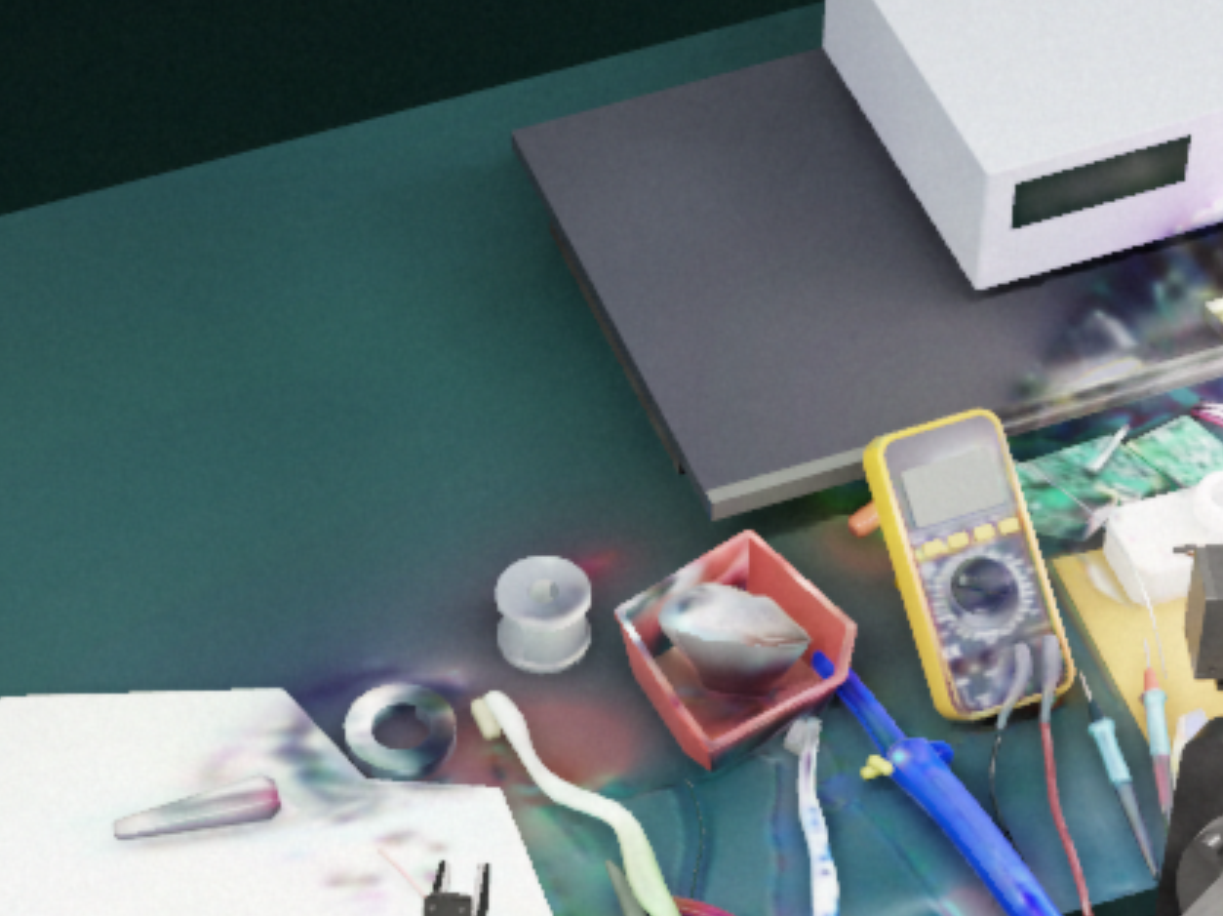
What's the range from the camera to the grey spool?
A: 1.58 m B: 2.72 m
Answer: B
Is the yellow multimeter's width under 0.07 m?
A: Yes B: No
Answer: B
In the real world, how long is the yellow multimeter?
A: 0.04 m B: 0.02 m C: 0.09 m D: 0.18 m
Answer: D
